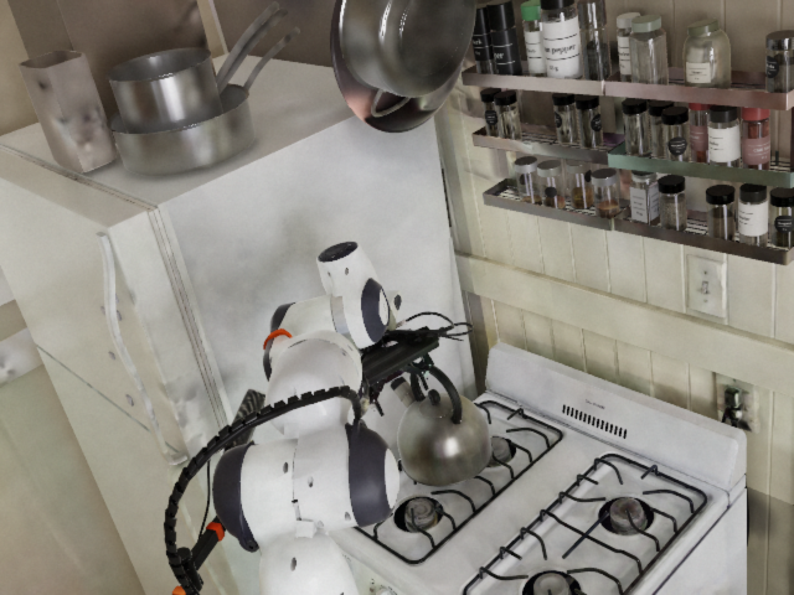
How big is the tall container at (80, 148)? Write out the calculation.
Physical size ~ 22.9 cm
Edge pixels: (49, 53), (90, 170)
Apparent size = sqrt((90 - 49)**2 + (170 - 53)**2) = 124 px
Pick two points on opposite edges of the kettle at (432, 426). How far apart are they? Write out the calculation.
Physical size ~ 17.7 cm
Edge pixels: (397, 434), (483, 417)
Apparent size = sqrt((483 - 397)**2 + (434 - 417)**2) = 88 px
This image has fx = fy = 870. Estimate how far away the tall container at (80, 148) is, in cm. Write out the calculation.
Depth = focal length * physical size / apparent size = 870 * 22.9 / 124 = 160.7 cm
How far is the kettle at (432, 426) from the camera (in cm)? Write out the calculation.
Depth = focal length * physical size / apparent size = 870 * 17.7 / 88 = 175.0 cm
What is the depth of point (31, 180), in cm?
161.2
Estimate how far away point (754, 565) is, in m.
1.842
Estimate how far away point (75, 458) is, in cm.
232.3
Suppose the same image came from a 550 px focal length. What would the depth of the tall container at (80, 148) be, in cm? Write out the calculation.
Depth = focal length * physical size / apparent size = 550 * 22.9 / 124 = 101.6 cm
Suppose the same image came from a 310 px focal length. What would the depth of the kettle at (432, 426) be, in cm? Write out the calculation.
Depth = focal length * physical size / apparent size = 310 * 17.7 / 88 = 62.4 cm
